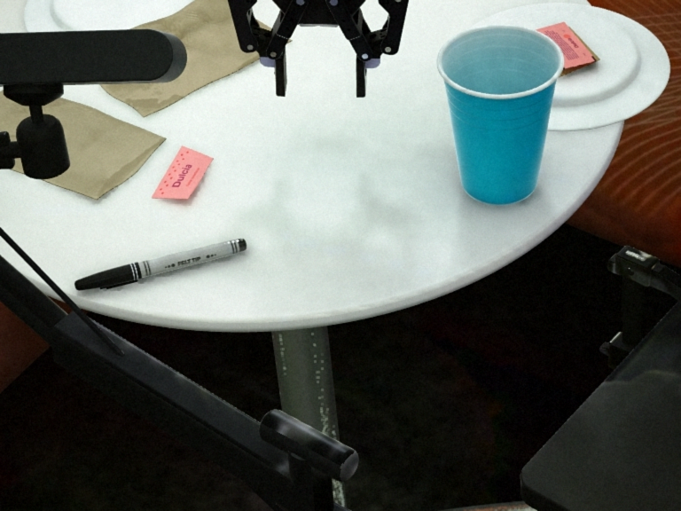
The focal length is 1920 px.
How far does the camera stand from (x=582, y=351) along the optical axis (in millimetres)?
2405

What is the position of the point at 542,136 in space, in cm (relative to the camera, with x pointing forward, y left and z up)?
(147.8, -15.5, 9.2)

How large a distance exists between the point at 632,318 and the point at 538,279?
1089 mm

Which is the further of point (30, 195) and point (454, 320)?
point (454, 320)

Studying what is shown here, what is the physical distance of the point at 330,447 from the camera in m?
0.98

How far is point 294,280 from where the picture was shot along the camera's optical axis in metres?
1.46

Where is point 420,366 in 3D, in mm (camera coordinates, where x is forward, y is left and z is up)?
(2398, -100, -139)

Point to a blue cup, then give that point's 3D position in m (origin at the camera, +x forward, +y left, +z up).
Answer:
(493,157), at (1.472, -0.117, 0.075)

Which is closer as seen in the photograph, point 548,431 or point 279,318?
point 279,318

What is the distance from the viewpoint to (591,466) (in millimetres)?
1303

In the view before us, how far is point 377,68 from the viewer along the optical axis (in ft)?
5.46

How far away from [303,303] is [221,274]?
2.89 inches

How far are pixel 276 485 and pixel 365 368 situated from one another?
1389 mm

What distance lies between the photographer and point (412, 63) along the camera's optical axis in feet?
5.47

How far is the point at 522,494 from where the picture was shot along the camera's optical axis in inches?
51.30

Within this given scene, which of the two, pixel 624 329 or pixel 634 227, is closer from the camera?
pixel 624 329

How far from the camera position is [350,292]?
1444mm

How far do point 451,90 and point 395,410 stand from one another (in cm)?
94.7

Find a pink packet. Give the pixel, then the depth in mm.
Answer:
[185, 167], 1561 mm
